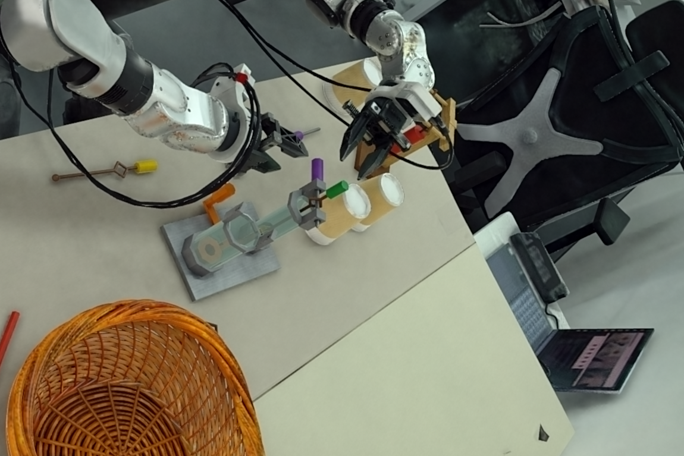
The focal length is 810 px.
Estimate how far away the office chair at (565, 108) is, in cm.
229.5
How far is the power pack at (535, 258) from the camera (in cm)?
199.9
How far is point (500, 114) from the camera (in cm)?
231.0
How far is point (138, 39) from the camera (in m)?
2.204
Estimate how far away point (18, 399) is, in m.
0.698
